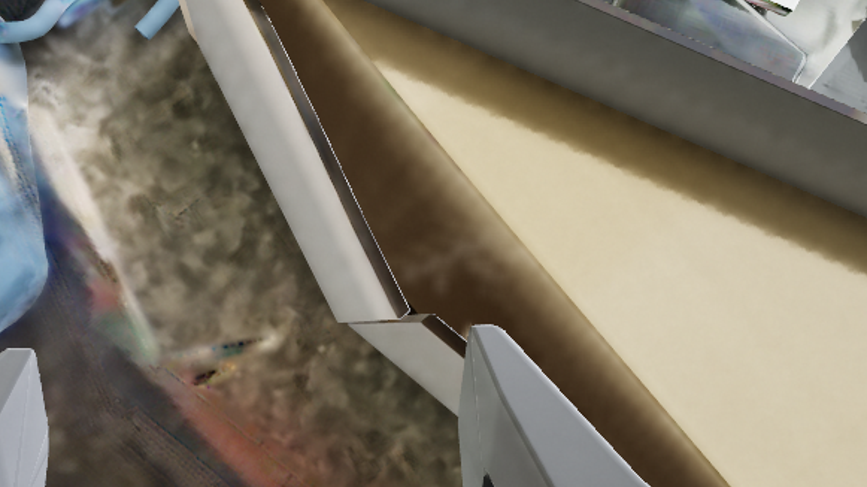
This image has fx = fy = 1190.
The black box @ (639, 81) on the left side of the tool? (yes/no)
No
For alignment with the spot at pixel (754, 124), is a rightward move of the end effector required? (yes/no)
Yes
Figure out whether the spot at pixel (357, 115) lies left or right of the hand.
Right
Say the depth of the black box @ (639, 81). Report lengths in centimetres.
Approximately 23.4 centimetres
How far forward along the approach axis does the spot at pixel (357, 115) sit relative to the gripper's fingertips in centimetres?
Approximately 18.3 centimetres
